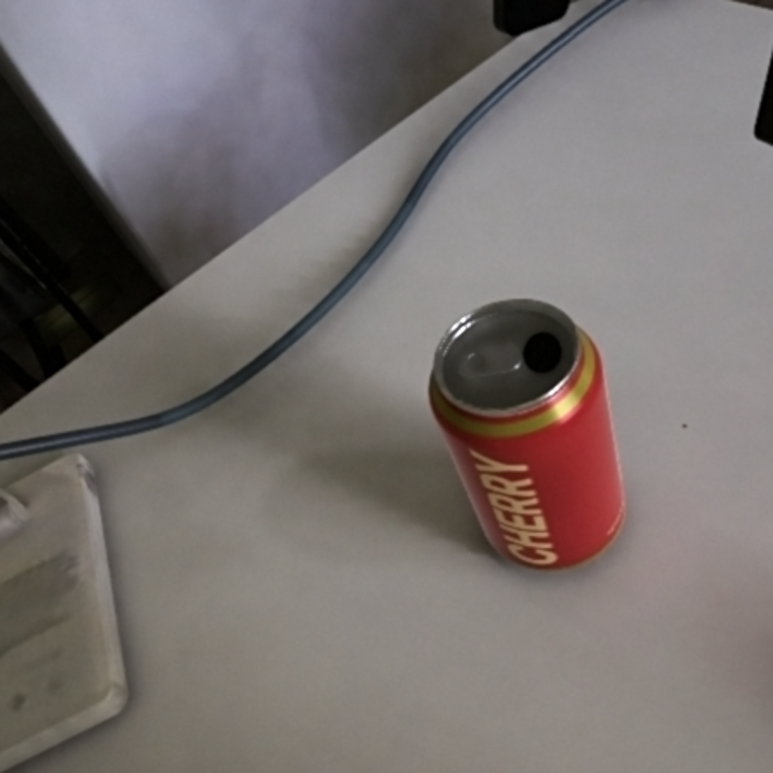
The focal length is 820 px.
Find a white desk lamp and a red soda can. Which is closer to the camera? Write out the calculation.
White desk lamp: at (0, 645), depth ≈ 44.9 cm
Red soda can: at (526, 397), depth ≈ 29.1 cm
Depths: 29.1 < 44.9
Closer to the camera: red soda can
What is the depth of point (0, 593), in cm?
47.2
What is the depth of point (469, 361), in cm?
31.1
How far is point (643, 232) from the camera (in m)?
0.475
